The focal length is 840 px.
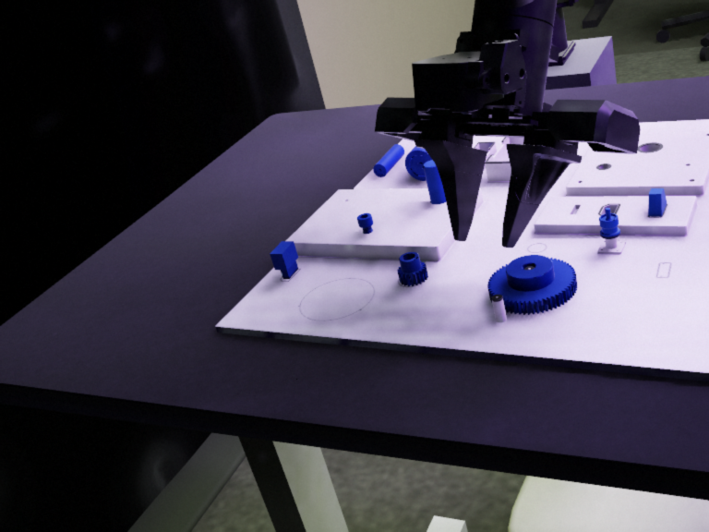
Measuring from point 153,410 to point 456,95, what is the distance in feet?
1.036

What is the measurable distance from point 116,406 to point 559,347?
333 mm

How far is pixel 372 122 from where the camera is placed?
40.94 inches

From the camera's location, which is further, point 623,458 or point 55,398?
point 55,398

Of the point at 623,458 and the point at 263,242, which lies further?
the point at 263,242

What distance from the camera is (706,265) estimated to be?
586mm

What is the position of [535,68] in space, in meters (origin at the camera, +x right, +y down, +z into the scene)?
(0.124, -0.135, 0.578)

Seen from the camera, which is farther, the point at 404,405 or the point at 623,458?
the point at 404,405

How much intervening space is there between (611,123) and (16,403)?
0.518 metres

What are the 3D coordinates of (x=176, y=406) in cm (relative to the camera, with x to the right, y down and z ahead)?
(-12.7, 10.1, 60.4)

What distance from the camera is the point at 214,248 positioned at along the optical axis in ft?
2.703

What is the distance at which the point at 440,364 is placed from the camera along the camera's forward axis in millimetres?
571

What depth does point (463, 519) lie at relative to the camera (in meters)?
1.596

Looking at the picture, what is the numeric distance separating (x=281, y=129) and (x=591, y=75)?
1.292ft

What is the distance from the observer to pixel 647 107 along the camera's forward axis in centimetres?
87.2

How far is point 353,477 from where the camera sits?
5.809 feet

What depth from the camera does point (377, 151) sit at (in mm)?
951
